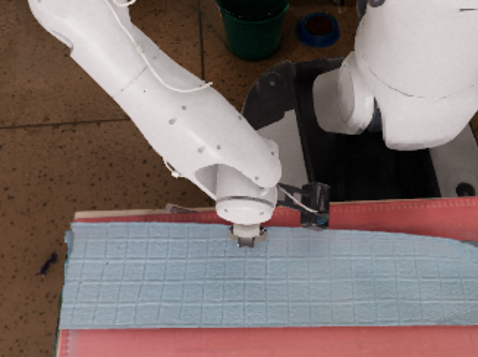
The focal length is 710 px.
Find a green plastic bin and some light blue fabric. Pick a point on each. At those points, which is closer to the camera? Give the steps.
Green plastic bin: pixel (245, 19), depth ≈ 224.8 cm
Light blue fabric: pixel (129, 268), depth ≈ 111.6 cm
Comparison: 111.6 < 224.8
Closer to the camera: light blue fabric
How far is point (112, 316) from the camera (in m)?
1.075
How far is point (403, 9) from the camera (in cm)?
93.9
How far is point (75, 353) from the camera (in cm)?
104.9
